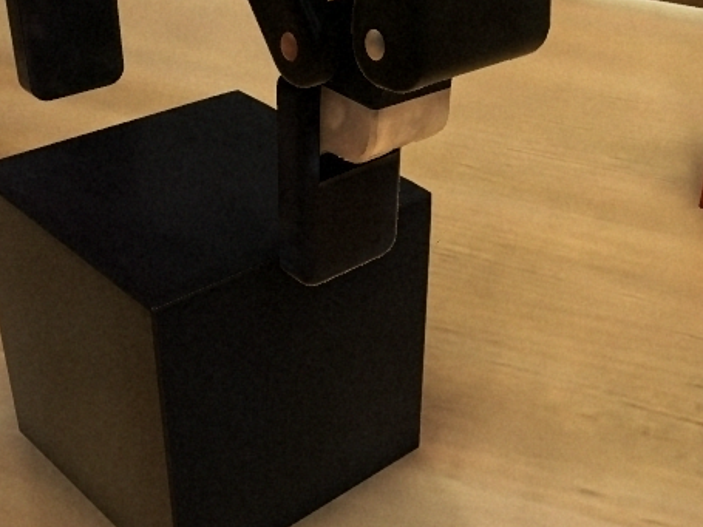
Ranking pixel (132, 2) and the black block at (90, 241) by distance from the camera, which comes out farther? Answer: pixel (132, 2)
Which one is closer up, pixel (677, 193) or pixel (302, 493)? Answer: pixel (302, 493)
Depth check: is pixel (48, 175) in front of pixel (472, 187) from the camera's point of view? Answer: yes
